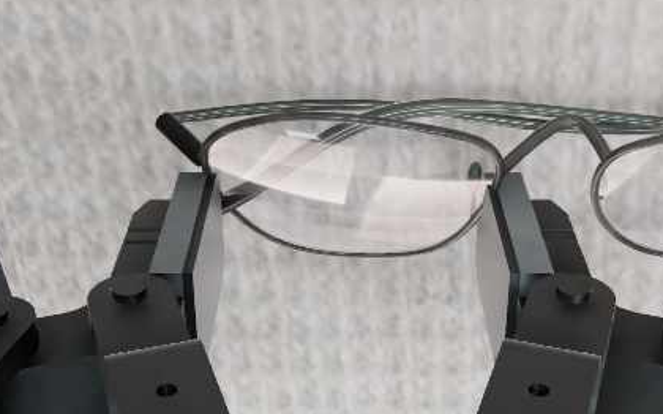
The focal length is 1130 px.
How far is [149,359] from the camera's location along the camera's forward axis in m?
0.139

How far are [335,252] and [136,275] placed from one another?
6.0 centimetres

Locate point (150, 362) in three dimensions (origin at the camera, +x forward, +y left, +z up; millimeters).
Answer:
(138, 22, -19)

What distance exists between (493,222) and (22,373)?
77 millimetres

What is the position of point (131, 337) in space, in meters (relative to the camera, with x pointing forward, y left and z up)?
(0.152, 0.027, -0.017)

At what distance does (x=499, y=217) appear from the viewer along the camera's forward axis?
183mm

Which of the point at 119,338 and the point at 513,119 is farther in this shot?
the point at 513,119

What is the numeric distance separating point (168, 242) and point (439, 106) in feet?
0.173

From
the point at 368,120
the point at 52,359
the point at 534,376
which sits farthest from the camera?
the point at 368,120

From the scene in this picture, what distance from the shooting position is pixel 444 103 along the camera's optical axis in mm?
194

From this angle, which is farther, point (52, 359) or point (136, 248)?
point (136, 248)

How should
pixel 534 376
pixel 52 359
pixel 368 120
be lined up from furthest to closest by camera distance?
pixel 368 120, pixel 52 359, pixel 534 376

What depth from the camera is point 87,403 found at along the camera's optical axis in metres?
0.160

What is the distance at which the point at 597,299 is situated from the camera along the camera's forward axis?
6.27 inches

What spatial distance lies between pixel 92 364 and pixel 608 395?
0.072 meters

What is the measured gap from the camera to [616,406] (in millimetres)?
159

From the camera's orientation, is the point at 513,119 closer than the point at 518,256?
No

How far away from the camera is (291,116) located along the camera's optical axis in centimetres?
17.9

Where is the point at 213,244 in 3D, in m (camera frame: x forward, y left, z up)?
(0.194, 0.020, -0.006)

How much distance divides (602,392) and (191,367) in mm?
59

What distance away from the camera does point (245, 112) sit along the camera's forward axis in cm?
19.9

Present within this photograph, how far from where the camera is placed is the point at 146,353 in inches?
5.51

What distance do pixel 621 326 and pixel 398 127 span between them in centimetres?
4.5
